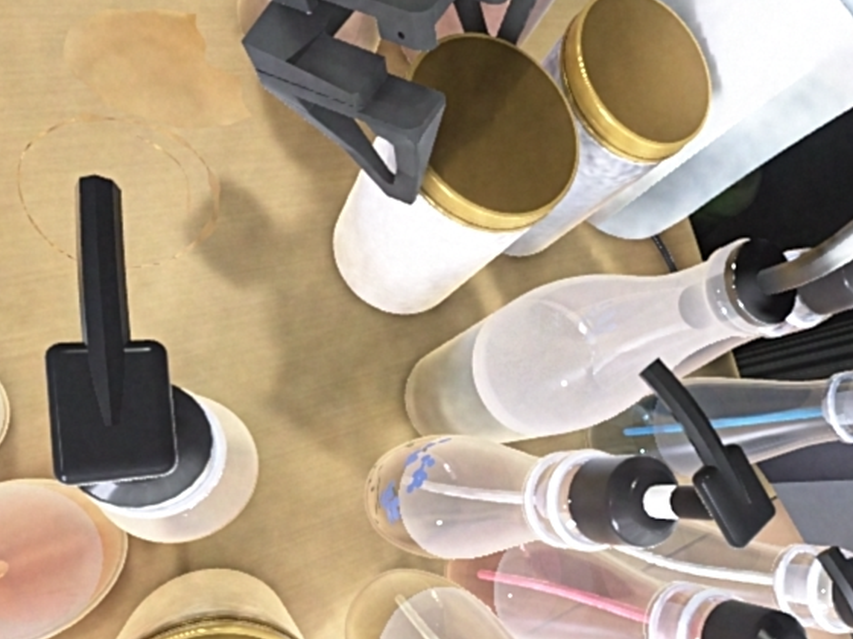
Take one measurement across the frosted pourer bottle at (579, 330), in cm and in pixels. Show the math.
Real size ≈ 6.3 cm
Opposite edges: (562, 280), (609, 418)
Size in the image = √((609 − 562)² + (418 − 280)²) = 146 px
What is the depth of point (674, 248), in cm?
54.7
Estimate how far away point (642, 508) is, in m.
0.184
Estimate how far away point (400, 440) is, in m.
0.419
